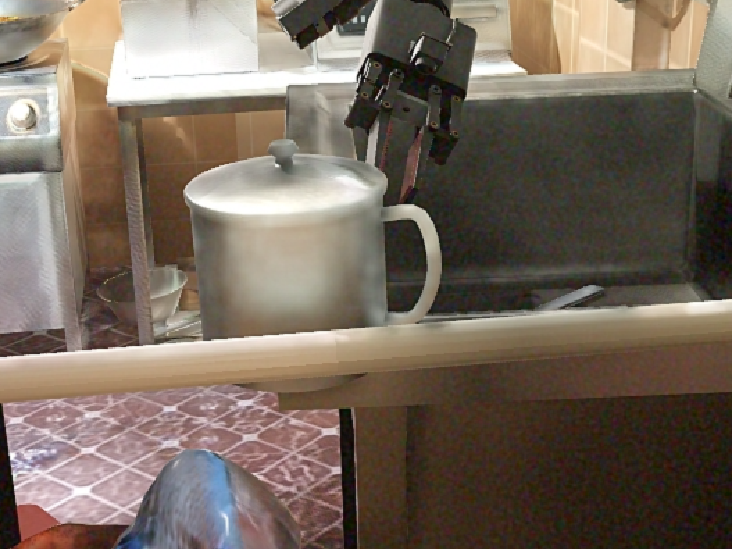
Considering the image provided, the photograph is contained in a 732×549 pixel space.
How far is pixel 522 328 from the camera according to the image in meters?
0.697

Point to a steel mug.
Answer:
[314, 261]

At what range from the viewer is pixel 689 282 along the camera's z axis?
1.509m

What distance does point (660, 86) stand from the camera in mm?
1491

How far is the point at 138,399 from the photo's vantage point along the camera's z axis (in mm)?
2505

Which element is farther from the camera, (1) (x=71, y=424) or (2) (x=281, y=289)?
(1) (x=71, y=424)

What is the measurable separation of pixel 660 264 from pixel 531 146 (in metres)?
0.226

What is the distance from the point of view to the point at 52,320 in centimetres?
260.3

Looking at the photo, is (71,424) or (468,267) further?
(71,424)

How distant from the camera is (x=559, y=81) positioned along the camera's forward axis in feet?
4.930

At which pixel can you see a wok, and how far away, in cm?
[14,36], 250.1 cm

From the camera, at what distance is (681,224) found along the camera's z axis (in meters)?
1.539

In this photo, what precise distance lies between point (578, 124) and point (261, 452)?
104.2cm

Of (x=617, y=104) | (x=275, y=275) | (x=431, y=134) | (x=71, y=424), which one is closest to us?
(x=275, y=275)

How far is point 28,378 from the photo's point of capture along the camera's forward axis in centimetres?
67.1

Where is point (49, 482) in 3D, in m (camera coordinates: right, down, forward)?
(-0.562, 0.369, 2.193)

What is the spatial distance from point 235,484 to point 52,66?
1.594m

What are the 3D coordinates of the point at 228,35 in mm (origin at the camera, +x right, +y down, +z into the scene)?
(-269, -467, 2443)

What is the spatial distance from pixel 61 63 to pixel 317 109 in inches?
56.20
